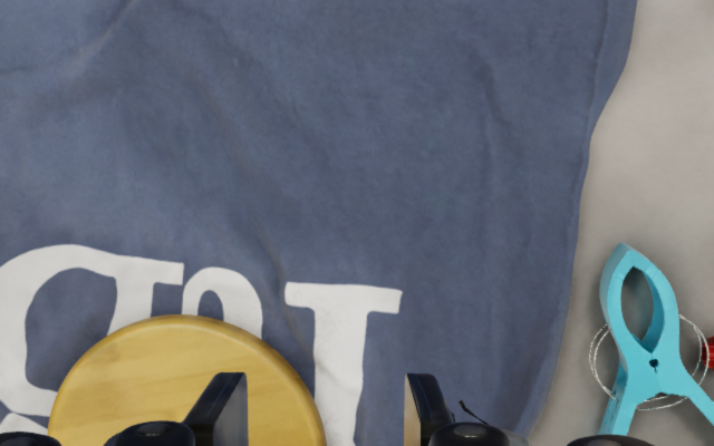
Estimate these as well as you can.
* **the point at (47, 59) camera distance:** 39.9 cm
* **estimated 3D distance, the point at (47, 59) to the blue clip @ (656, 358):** 36.1 cm
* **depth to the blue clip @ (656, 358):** 36.3 cm
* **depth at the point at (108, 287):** 40.9 cm
